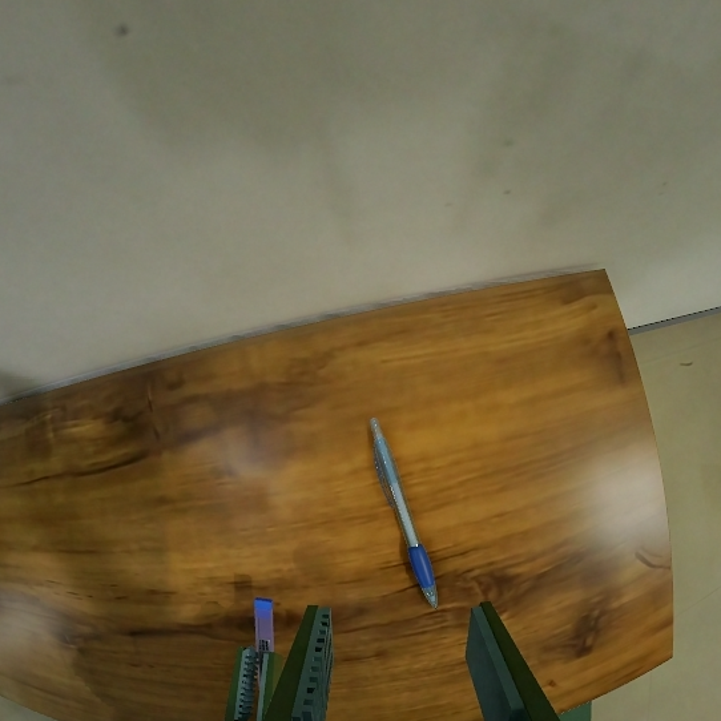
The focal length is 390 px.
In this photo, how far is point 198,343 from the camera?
0.27 meters

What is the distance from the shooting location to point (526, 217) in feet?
0.60

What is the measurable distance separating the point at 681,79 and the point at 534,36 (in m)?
0.07

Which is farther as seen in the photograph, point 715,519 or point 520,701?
point 715,519

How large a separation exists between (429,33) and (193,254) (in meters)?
0.13

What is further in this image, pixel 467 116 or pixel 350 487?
pixel 350 487

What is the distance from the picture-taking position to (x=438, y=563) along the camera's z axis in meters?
0.23

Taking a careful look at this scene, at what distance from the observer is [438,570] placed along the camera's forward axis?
0.23 m

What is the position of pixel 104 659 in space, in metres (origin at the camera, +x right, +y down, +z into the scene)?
(-0.225, 0.255, 0.216)

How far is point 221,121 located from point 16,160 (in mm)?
69

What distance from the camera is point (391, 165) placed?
0.13 m

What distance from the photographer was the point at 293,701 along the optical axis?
63 millimetres

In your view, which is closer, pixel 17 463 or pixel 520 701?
pixel 520 701

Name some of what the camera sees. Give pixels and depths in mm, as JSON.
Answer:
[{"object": "blue mechanical pencil", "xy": [386, 459], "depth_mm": 233}]

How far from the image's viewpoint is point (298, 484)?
243mm

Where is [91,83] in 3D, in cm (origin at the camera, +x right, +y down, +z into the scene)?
(-7.1, -7.1, 6.6)

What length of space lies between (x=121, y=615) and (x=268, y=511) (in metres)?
0.17

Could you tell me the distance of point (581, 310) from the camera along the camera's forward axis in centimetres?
25.7
